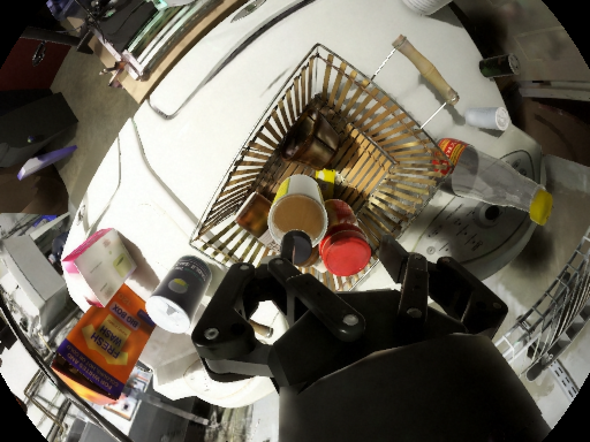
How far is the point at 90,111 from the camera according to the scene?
3.419 ft

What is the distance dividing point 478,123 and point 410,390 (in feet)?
1.530

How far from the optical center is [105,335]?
0.329m

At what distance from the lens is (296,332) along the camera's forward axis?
0.252ft

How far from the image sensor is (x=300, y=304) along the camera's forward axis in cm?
10.1

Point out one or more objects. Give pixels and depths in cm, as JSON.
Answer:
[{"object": "dark can", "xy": [172, 296], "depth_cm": 31.0}, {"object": "washing machine", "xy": [83, 222], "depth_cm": 44.4}, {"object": "black small can", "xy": [492, 69], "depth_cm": 25.2}, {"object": "basket", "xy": [443, 89], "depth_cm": 20.4}, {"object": "white appliance", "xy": [225, 32], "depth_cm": 31.5}, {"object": "container", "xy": [293, 196], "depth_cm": 24.7}]

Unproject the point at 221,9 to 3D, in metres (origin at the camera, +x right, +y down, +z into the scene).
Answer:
(-0.172, -0.497, 0.353)

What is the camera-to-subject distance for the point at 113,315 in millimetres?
378

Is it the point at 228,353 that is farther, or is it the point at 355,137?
the point at 355,137

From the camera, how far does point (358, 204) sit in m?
0.391

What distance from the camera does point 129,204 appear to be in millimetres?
384

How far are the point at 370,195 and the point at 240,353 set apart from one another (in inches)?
14.44

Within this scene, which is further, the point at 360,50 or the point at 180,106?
the point at 180,106

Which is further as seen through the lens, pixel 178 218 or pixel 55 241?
pixel 55 241

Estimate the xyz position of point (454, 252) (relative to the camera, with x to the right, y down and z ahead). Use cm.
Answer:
(27.6, 5.5, 32.6)

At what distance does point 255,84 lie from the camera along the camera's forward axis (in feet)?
1.040

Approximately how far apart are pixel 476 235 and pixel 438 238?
74 mm

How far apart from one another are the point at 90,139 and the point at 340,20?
181.6 centimetres
